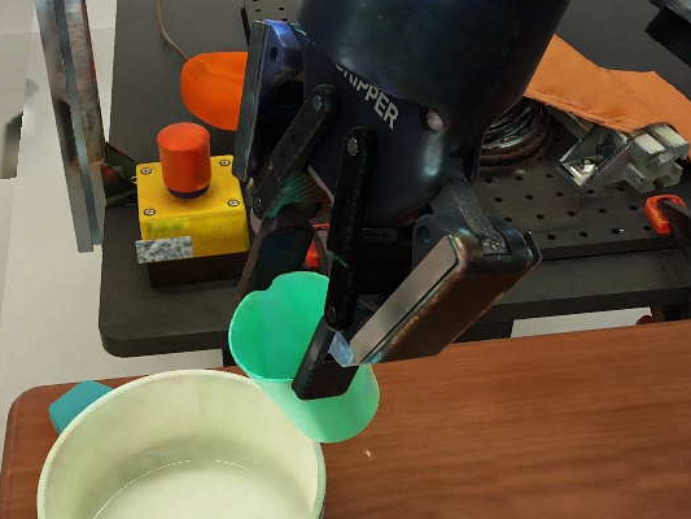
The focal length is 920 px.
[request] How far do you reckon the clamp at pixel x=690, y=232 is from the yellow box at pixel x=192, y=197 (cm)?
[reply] 35.6 cm
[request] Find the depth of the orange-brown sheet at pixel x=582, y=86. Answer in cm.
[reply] 76.8 cm
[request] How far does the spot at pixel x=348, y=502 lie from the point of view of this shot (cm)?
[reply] 46.7 cm
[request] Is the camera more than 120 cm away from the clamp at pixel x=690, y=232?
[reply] no
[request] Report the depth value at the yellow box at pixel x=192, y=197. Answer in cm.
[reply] 63.8 cm
